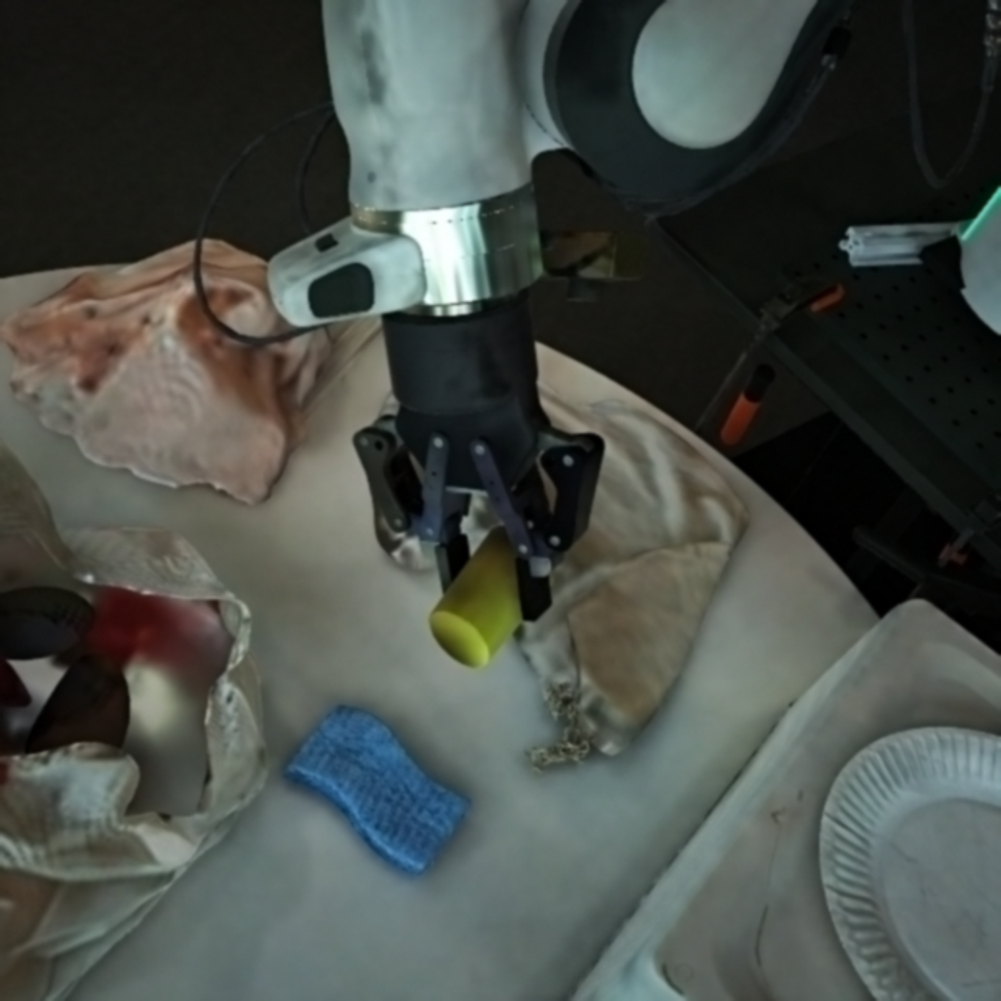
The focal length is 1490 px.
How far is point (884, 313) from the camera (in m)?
1.23
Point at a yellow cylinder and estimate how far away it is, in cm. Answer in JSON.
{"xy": [468, 631], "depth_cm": 76.4}
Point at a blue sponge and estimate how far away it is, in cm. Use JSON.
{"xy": [423, 814], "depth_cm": 94.2}
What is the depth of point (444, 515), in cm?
78.7
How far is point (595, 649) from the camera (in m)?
1.04
